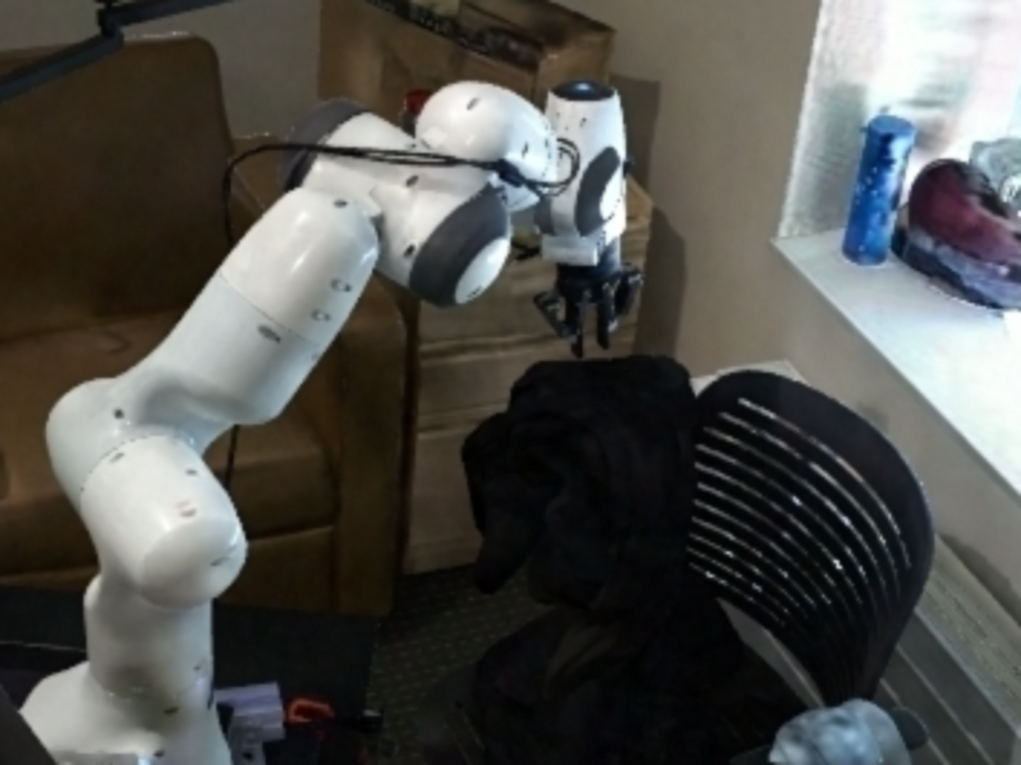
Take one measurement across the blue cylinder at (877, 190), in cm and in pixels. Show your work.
Real size ≈ 22.9 cm
Opposite edges: (866, 265), (889, 115)
Apparent size = √((889 - 866)² + (265 - 115)²) = 152 px
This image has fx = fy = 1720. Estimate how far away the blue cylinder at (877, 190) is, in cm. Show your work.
Depth = focal length · real size / apparent size = 1720 · 22.9 / 152 = 259.1 cm
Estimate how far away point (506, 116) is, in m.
1.49
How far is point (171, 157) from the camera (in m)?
2.90
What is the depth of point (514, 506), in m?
2.21
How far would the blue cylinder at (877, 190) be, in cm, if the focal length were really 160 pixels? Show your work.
Depth = focal length · real size / apparent size = 160 · 22.9 / 152 = 24.1 cm
